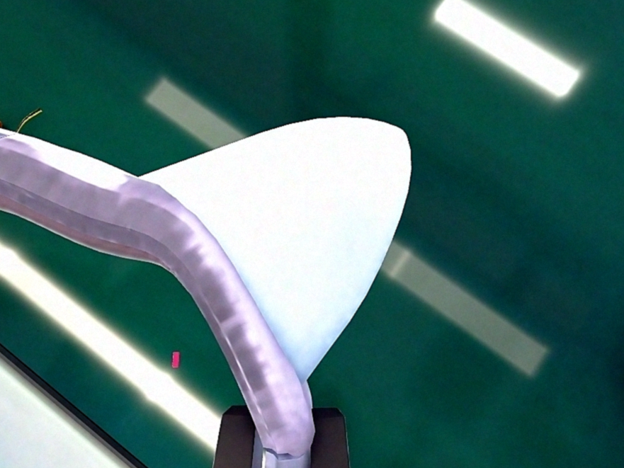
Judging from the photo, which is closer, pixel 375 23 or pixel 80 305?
pixel 80 305

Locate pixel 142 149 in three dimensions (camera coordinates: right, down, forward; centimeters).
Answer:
(-8.9, -4.5, 23.6)

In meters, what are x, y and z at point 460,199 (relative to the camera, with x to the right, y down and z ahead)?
(0.077, -0.018, 0.234)

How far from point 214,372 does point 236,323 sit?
0.436 feet

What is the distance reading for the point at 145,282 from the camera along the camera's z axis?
0.724 feet

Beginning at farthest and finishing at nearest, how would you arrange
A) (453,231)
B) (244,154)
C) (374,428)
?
(453,231), (374,428), (244,154)

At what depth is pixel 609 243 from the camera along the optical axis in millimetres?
231

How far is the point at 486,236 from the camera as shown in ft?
0.754

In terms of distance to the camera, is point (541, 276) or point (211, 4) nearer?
point (541, 276)

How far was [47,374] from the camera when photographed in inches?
8.27

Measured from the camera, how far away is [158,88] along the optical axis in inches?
9.61

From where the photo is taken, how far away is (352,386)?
0.212m

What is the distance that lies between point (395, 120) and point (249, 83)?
8.1 centimetres

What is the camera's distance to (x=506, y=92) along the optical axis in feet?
0.814

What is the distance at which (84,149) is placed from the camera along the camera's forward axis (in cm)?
23.5

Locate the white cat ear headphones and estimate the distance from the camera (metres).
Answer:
[301,248], 0.096 metres

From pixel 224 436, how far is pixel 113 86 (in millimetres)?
210
